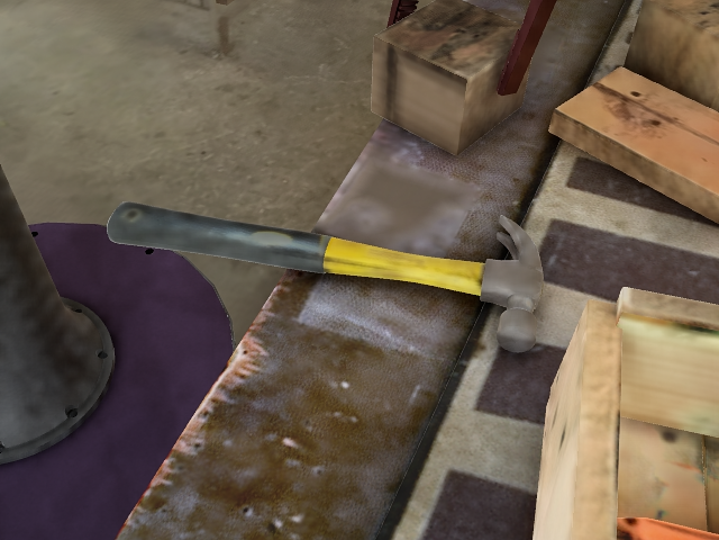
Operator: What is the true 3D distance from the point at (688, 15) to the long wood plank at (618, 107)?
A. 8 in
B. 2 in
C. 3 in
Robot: C. 3 in
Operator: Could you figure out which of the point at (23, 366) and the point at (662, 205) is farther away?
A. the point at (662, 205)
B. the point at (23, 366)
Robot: B. the point at (23, 366)
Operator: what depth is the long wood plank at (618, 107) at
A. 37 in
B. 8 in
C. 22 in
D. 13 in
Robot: C. 22 in
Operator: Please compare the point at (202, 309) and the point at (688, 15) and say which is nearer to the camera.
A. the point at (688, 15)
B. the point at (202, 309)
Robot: A. the point at (688, 15)
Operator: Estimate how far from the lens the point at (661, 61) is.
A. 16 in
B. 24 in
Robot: B. 24 in
